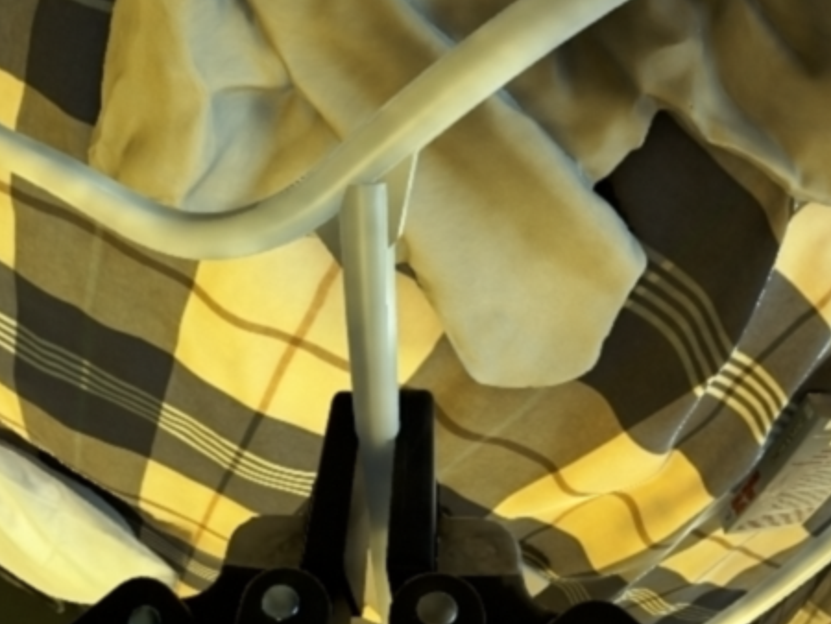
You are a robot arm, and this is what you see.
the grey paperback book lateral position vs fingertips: right by 33.4 cm
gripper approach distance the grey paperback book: 11.9 cm
